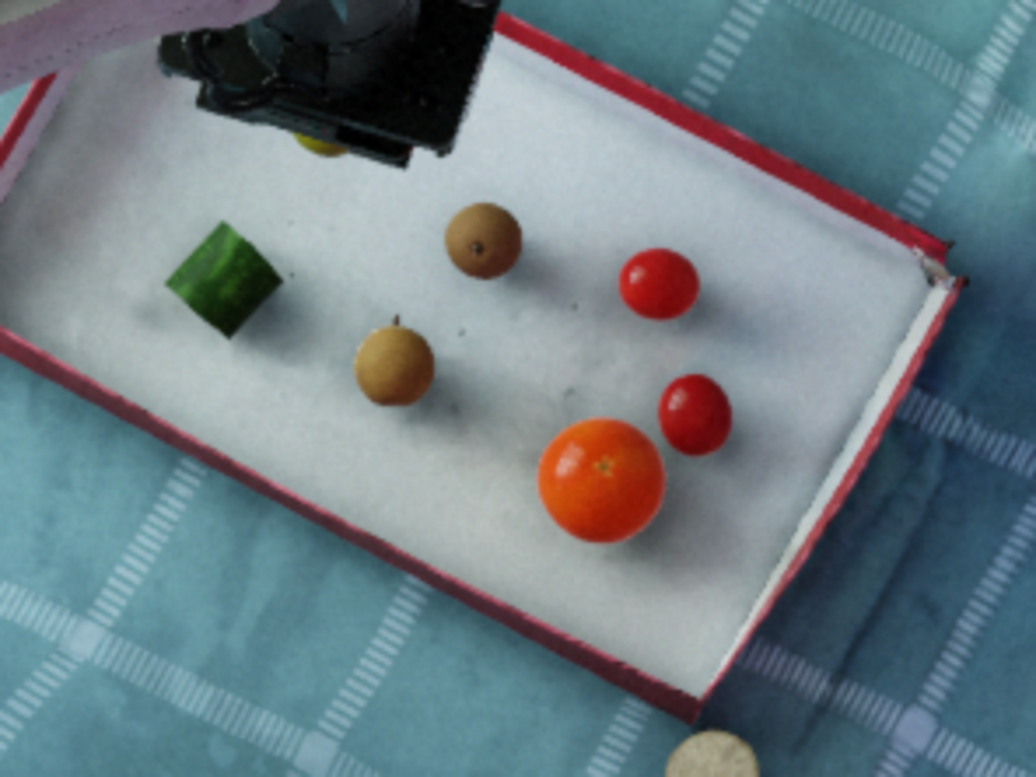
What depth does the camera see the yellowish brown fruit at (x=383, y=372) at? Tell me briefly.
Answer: The estimated depth of the yellowish brown fruit at (x=383, y=372) from the camera is 251 cm.
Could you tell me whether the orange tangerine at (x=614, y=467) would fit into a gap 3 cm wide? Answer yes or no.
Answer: No.
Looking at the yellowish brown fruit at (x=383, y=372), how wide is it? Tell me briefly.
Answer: In reality, the yellowish brown fruit at (x=383, y=372) is 3 cm wide.
